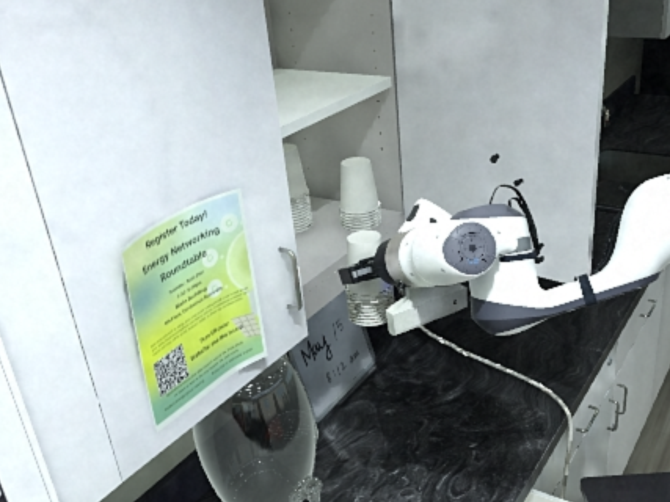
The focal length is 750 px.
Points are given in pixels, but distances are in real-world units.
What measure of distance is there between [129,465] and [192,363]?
15.3 cm

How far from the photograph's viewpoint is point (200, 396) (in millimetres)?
1077

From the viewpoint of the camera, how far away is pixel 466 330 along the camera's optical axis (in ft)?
6.803

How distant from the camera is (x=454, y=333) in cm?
206.6

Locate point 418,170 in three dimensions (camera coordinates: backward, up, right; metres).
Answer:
(-1.458, 0.157, 0.163)

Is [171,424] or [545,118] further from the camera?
[545,118]

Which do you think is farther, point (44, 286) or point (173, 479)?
point (173, 479)

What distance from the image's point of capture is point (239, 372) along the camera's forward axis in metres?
1.140

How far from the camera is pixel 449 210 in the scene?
144.6 centimetres

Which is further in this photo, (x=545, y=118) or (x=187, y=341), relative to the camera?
(x=545, y=118)

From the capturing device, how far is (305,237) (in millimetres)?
1458

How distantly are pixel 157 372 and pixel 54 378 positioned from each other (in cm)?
15.2

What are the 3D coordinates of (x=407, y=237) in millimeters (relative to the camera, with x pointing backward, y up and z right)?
(-1053, 19, 102)

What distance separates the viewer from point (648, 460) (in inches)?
105.08

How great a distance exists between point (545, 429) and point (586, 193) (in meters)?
0.661

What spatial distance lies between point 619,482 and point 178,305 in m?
1.055

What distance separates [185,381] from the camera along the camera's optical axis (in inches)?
41.28

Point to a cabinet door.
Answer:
(143, 66)
